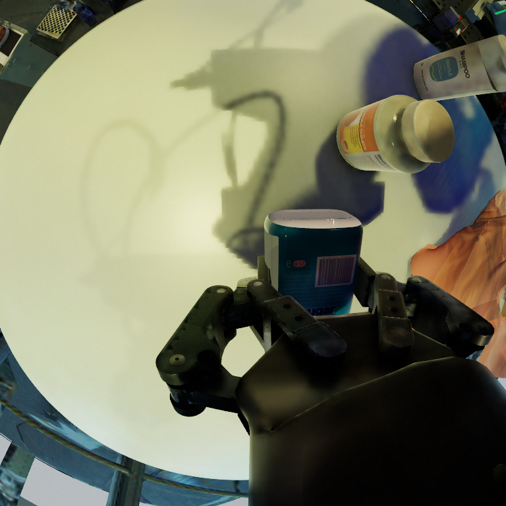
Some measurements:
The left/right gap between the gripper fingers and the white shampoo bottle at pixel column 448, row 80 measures 14 cm to the right.
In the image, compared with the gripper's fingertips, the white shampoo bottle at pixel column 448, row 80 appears higher.
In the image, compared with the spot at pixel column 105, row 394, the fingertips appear higher.
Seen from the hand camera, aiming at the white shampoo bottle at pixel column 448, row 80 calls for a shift up.
